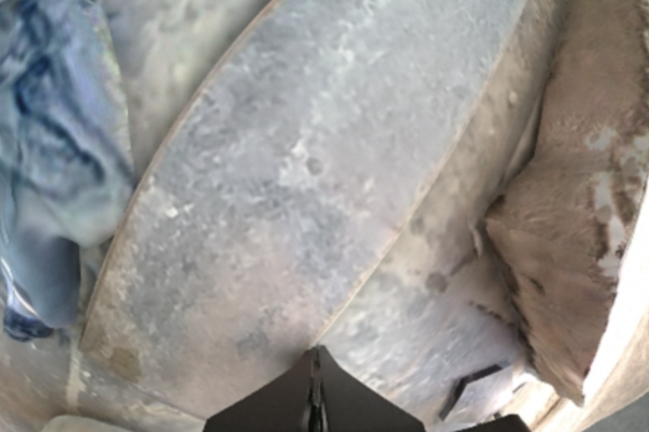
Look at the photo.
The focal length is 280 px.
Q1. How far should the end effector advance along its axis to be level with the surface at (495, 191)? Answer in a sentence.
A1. The approach depth from the fingertips to the surface at (495, 191) is about 2.0 centimeters.

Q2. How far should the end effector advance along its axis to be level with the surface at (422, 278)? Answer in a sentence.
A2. The approach depth from the fingertips to the surface at (422, 278) is about 1.5 centimeters.

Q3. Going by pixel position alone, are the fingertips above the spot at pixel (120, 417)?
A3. Yes.

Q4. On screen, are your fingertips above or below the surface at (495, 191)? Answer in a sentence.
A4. The fingertips appear below the surface at (495, 191) in the frame.

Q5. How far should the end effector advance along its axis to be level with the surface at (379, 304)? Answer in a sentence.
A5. The approach depth from the fingertips to the surface at (379, 304) is about 1.1 centimeters.

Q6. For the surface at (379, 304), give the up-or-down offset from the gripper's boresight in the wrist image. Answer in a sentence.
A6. Viewed through the wrist-mounted camera, the surface at (379, 304) is displaced vertically from the gripper's boresight by 2.4 centimeters up.

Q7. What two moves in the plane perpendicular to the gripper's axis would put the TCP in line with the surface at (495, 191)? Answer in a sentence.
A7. To center the surface at (495, 191) on the tool axis, the gripper moves 9.3 centimeters to the right and 7.7 centimeters up.

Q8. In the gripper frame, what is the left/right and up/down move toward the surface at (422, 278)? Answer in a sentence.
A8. In gripper coordinates, pointing the fingers straight at the surface at (422, 278) calls for a shift of 5.0 centimeters to the right and 3.5 centimeters up.

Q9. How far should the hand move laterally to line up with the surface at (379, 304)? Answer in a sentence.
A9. With respect to the gripper tips, the lateral displacement of the surface at (379, 304) is 2.9 centimeters to the right.

